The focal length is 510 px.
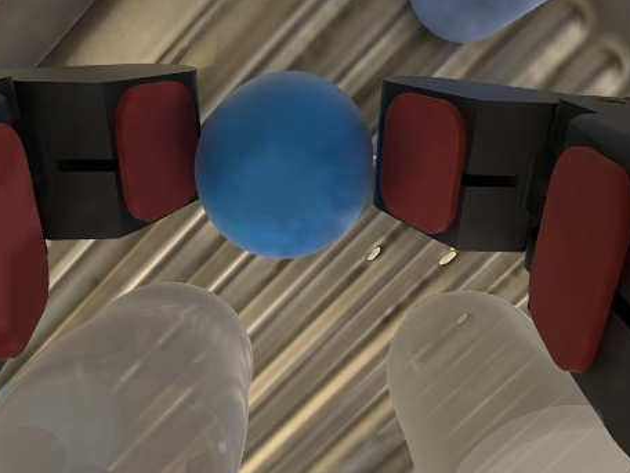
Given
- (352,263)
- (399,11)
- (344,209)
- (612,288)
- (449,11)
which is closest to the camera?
(612,288)

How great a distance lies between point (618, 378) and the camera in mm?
69

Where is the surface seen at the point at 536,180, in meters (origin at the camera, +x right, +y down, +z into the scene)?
(0.053, -0.013, 0.119)

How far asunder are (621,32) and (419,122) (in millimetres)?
114

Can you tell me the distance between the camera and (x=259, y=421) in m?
0.214

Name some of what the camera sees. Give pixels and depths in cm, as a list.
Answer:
- clear plastic bottle (123,426): 11.2 cm
- bottle brush (37,26): 16.3 cm

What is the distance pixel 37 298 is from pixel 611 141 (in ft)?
0.323

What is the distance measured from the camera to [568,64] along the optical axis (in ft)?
0.614

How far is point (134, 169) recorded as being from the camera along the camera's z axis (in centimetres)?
12.6

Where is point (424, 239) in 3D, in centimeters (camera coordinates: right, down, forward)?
(4.3, 0.1, 19.8)

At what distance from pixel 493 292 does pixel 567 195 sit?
0.130 metres

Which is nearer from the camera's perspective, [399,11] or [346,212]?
[346,212]

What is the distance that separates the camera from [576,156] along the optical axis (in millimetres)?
80

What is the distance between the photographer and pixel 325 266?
199mm

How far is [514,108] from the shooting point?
11.5 centimetres

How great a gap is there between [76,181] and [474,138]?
94 millimetres

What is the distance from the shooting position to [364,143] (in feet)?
0.424

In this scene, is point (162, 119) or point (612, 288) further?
point (162, 119)
